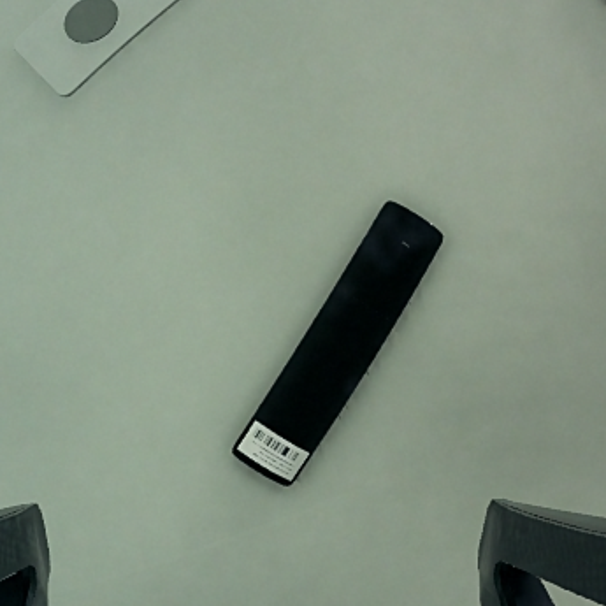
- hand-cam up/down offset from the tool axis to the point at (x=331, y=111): 11.2 centimeters up
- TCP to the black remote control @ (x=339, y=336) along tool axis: 16.8 centimeters
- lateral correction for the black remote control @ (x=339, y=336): right
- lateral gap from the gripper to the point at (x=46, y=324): 10.9 centimeters left
